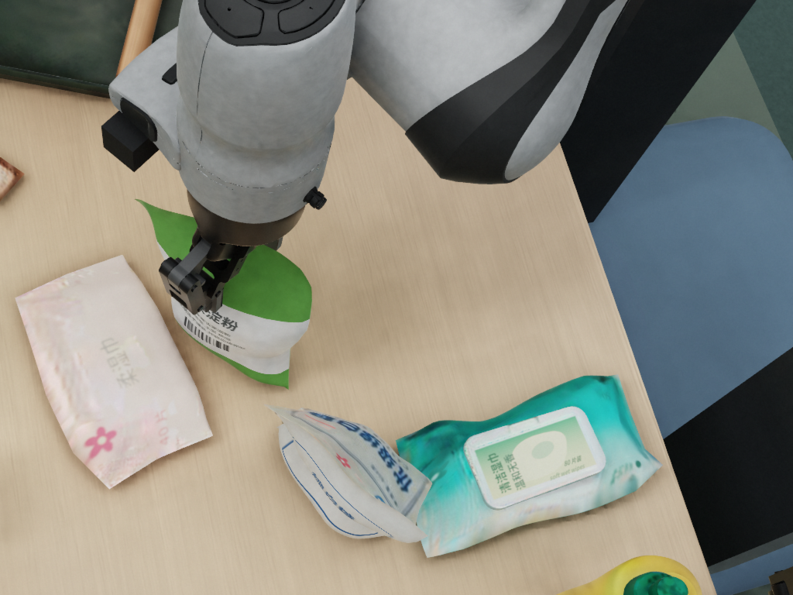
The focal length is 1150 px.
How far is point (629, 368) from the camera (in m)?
1.021
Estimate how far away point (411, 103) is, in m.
0.593
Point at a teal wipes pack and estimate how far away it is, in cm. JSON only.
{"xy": [521, 464], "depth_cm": 91.1}
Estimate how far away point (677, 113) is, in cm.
203.1
